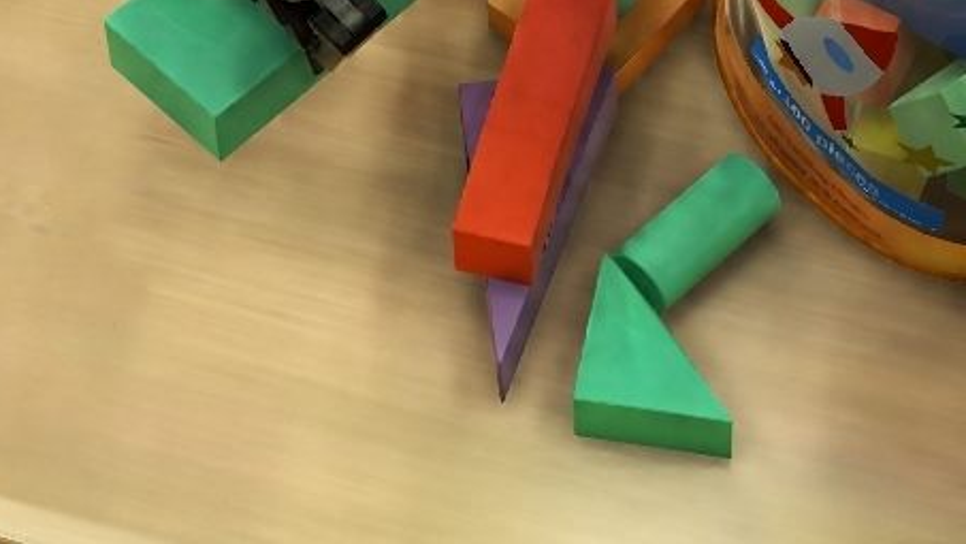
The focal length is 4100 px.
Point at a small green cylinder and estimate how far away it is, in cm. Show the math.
Position in the image: (687, 259)
Endpoints: (673, 201), (723, 257)
Apparent size = sqrt((723 - 673)^2 + (257 - 201)^2) = 75 px
Real size ≈ 3.4 cm
Depth = focal length * real size / apparent size = 4100 * 3.4 / 75 = 185.9 cm
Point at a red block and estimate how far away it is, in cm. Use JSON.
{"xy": [514, 129], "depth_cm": 184.6}
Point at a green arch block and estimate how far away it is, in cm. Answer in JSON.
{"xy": [246, 54], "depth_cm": 184.0}
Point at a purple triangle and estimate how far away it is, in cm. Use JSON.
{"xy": [512, 308], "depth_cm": 183.8}
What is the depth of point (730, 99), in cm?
193.0
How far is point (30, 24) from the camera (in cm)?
197.9
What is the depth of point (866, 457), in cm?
183.1
